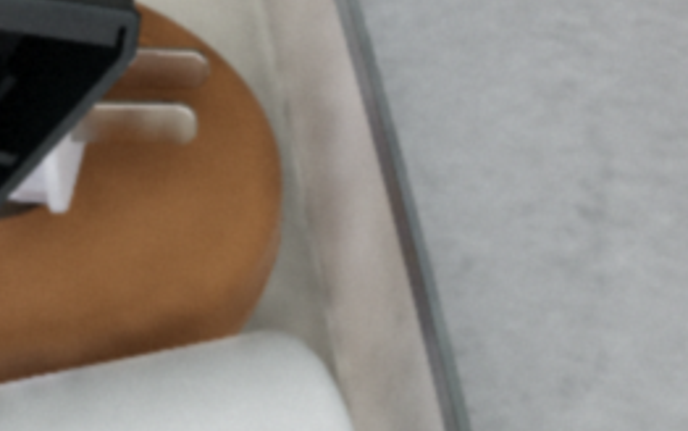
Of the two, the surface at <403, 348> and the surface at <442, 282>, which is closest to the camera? The surface at <403, 348> sits closer.
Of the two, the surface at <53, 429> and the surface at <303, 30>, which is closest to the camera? The surface at <53, 429> sits closer.
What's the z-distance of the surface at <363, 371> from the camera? 351 mm or so.
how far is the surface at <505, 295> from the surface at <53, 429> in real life Best guess: 104 mm.
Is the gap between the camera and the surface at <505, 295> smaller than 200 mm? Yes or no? no
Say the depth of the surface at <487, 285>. I'd estimate 386 mm.
